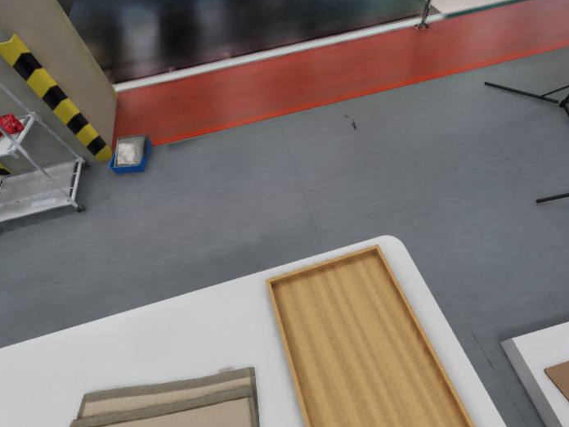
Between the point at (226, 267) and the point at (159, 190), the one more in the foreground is the point at (226, 267).
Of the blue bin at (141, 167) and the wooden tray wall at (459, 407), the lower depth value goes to the wooden tray wall.
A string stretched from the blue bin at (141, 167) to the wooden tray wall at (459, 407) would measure 2.04 metres.
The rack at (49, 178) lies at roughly 1.65 metres from the camera.
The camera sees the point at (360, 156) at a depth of 1.89 metres.
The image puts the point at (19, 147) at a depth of 1.49 metres.
